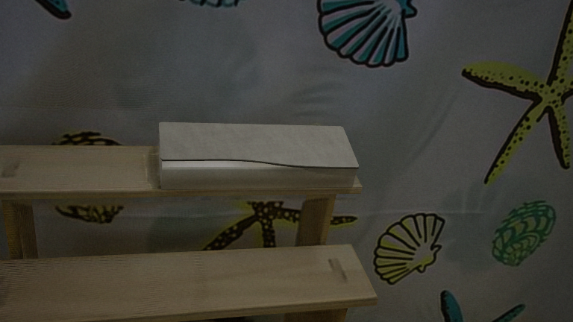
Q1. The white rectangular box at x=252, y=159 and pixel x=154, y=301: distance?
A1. 5.0 inches

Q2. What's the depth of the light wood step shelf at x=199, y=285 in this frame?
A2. 15.3 inches

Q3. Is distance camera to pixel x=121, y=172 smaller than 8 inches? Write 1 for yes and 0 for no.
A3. 0

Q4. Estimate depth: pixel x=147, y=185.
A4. 15.3 inches

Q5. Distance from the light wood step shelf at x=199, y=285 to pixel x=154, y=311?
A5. 1.6 inches

